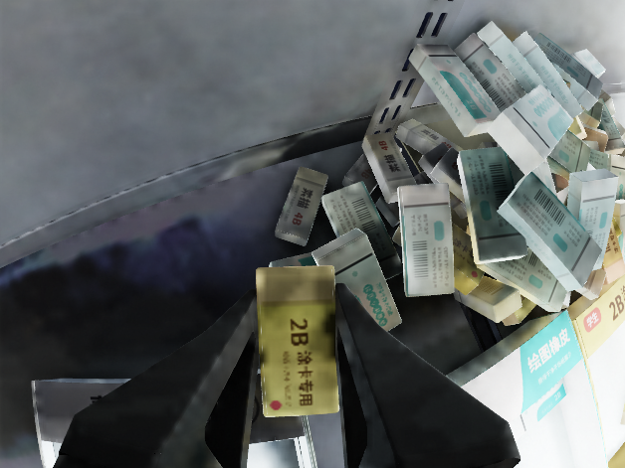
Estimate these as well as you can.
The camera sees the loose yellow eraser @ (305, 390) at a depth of 10 cm.
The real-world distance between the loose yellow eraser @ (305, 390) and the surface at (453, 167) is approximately 13 cm.
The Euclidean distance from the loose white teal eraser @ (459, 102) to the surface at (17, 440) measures 31 cm.
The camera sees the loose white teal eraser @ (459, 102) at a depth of 13 cm.
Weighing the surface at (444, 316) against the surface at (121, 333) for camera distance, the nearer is the surface at (121, 333).
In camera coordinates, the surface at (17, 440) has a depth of 11 cm.
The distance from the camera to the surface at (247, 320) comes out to 9 cm.
